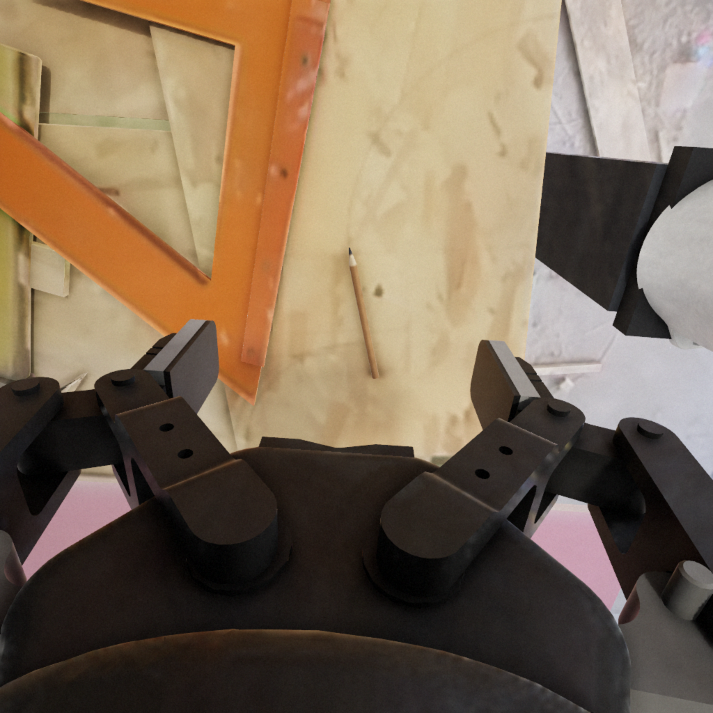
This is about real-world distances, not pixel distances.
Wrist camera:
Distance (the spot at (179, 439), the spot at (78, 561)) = 2.3 centimeters
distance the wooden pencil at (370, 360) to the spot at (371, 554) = 39.2 centimeters
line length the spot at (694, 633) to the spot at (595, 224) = 52.3 centimeters
